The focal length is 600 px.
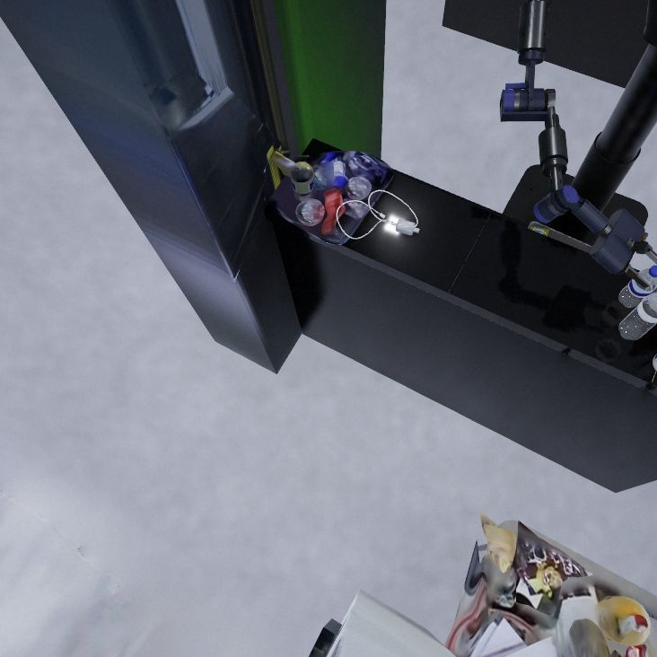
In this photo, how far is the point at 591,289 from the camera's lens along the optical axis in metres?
1.760

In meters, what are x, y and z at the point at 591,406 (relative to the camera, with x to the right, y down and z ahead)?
(0.872, 0.257, 1.989)

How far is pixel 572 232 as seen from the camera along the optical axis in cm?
252.8

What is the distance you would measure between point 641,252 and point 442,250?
1.782 feet

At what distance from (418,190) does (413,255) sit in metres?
0.237

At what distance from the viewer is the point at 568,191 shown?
1.532m

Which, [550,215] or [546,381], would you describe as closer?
[550,215]

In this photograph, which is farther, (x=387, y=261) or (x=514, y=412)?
(x=514, y=412)

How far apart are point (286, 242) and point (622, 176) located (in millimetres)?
1240

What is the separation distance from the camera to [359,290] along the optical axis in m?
2.151

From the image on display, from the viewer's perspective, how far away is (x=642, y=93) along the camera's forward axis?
5.984 ft

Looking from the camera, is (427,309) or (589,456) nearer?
(427,309)

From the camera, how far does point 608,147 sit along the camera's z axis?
2.065 meters

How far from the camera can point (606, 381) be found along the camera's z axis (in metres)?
1.785

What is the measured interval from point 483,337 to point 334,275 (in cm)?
56.6

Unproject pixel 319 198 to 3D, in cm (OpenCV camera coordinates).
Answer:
(-2.6, -42.0, 193.1)

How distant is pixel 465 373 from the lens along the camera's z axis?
7.615 feet
